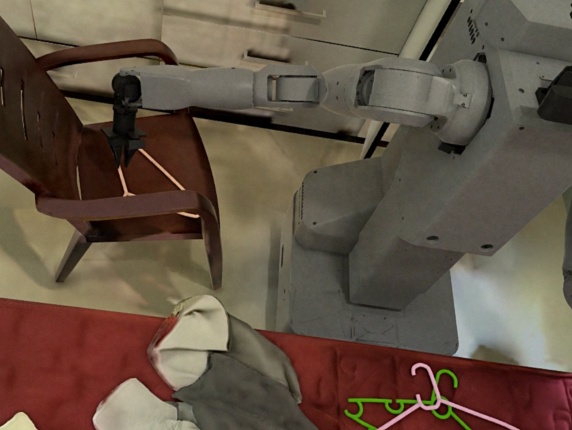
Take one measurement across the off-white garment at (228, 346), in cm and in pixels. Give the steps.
Actual size ≈ 29.9 cm
Endpoints: (152, 338), (285, 353)
Apparent size = √((285 - 152)² + (353 - 338)²) = 134 px
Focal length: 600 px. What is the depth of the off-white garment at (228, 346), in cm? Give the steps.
Depth = focal length · actual size / apparent size = 600 · 29.9 / 134 = 133.9 cm
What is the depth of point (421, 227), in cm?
124.1
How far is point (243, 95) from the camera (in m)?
1.450
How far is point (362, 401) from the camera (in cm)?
134.1
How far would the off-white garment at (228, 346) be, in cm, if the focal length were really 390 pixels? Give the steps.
Depth = focal length · actual size / apparent size = 390 · 29.9 / 134 = 87.0 cm
